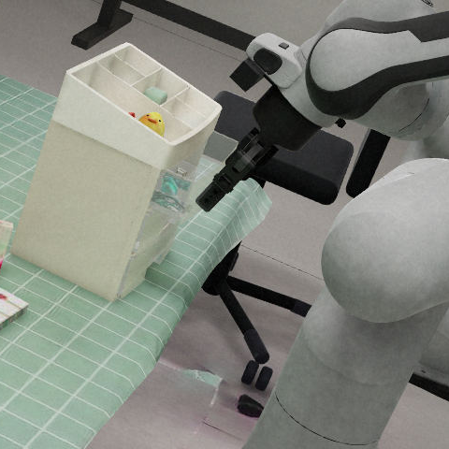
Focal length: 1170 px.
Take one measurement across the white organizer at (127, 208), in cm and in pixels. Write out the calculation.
Actual size ≈ 31.6 cm
Opposite edges: (57, 275), (172, 72)
Apparent size = √((172 − 57)² + (275 − 72)²) = 233 px
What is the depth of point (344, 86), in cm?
114.5
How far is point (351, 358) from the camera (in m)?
1.034
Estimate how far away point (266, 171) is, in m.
2.800
